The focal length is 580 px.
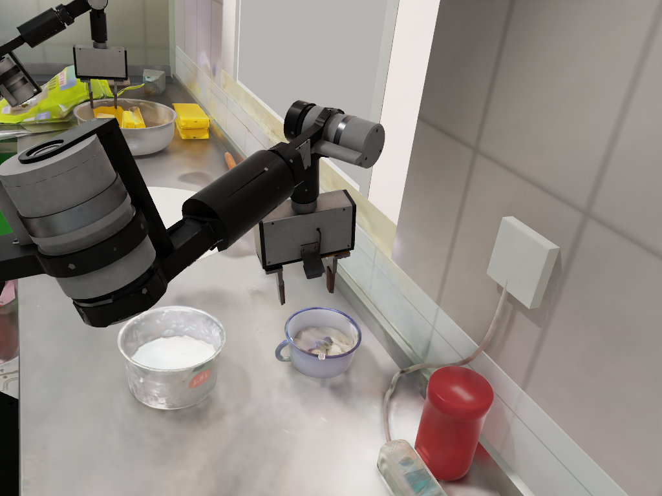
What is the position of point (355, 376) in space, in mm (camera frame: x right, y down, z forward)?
(41, 219, 988)

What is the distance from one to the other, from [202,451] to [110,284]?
1.423 ft

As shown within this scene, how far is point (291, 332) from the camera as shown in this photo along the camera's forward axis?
101.3cm

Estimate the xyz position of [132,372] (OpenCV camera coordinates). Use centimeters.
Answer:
(-29.1, 18.3, 85.3)

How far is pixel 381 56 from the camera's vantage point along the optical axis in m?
0.988

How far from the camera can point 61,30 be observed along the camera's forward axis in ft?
5.317

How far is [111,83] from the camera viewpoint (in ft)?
7.590

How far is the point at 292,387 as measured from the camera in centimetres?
94.8

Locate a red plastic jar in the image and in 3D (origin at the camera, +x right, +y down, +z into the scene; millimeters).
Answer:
[446, 433], at (154, 247, 775)

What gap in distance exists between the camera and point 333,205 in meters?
0.822

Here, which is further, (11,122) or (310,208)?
(11,122)

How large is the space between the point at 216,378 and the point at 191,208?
1.389ft

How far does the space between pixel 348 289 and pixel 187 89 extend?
1460 millimetres

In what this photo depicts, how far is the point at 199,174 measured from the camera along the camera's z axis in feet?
5.472

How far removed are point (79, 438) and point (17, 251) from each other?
1.430 feet

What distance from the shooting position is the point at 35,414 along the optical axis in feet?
2.746

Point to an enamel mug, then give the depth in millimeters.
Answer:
(310, 329), 1040 millimeters

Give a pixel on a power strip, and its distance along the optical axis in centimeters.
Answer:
(416, 473), 77.9 centimeters

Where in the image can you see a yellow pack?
(193, 118)

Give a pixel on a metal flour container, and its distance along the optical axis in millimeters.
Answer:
(152,343), 954 millimeters

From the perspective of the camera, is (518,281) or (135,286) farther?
(518,281)
